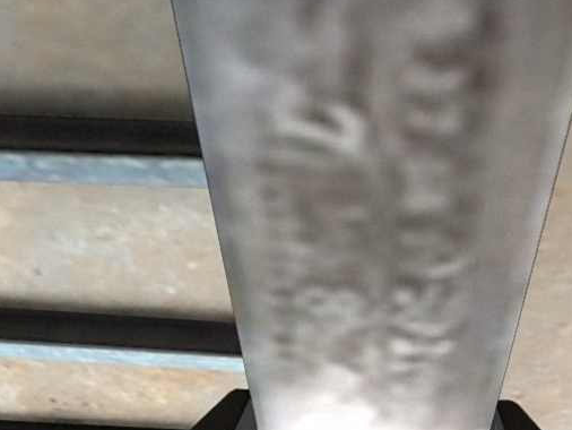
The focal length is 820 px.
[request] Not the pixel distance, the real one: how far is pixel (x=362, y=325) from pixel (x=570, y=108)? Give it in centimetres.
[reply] Straight line: 3.7 centimetres.
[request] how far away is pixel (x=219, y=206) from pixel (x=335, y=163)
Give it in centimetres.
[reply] Straight line: 1.3 centimetres.
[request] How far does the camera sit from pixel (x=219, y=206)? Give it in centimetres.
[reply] Close to 8.2 centimetres.
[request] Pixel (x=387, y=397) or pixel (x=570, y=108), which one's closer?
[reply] Looks like pixel (x=570, y=108).
